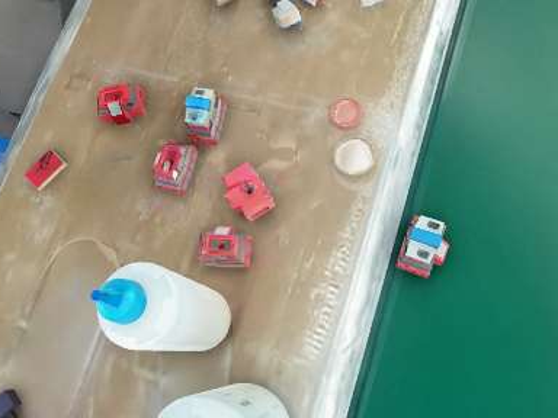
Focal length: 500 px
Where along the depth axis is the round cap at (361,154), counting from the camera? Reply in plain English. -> 19 inches, roughly.
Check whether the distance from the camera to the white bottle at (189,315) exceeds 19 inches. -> No
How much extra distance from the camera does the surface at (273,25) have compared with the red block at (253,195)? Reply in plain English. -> 3 inches.
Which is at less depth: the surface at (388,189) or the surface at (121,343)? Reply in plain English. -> That would be the surface at (121,343).
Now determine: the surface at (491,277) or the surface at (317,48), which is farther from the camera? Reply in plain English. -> The surface at (317,48) lies farther out.
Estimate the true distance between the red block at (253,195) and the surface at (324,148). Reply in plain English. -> Around 4 inches, point to point.
